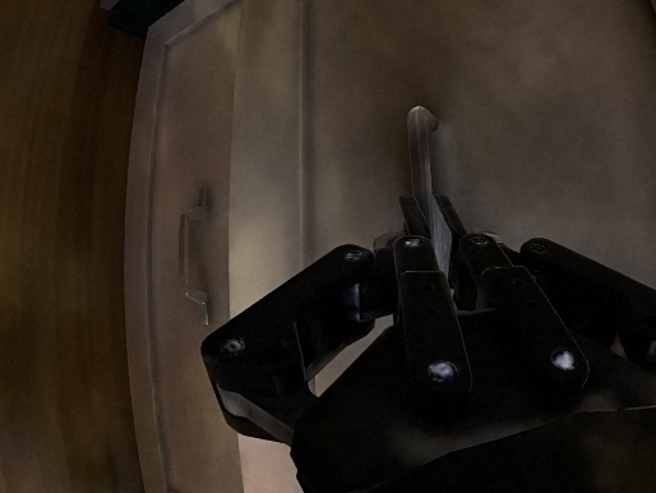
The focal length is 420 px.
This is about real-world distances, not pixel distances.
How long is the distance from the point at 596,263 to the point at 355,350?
0.401 ft

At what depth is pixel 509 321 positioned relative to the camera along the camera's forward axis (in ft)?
0.287

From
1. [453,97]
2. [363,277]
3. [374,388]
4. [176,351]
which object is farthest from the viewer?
[176,351]

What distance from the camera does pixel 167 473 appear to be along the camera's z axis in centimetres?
43.8

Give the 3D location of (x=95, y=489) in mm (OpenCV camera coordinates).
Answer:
(-362, 369, 504)

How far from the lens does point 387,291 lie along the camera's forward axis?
0.407 ft

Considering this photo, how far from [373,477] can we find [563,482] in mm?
35

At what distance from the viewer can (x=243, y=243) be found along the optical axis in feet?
0.775

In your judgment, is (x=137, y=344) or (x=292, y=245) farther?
(x=137, y=344)

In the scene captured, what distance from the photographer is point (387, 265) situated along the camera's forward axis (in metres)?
0.127

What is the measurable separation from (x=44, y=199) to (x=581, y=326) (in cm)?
62.8

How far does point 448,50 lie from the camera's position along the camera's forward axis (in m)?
0.182

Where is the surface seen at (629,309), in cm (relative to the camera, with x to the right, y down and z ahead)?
(7.7, 1.7, 8.8)

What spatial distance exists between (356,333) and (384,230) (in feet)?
0.261

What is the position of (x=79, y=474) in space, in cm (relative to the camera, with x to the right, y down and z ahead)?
(-37.4, 33.6, 49.1)

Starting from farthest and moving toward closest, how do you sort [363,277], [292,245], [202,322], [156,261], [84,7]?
[84,7], [156,261], [202,322], [292,245], [363,277]

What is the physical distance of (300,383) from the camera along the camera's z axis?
0.088 m

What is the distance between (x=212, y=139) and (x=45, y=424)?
457mm

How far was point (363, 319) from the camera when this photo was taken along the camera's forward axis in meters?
0.126

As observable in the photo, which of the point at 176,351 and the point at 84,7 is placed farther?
the point at 84,7

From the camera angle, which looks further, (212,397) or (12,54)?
(12,54)

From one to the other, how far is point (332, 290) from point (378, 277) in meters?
0.018

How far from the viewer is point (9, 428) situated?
41.9 centimetres
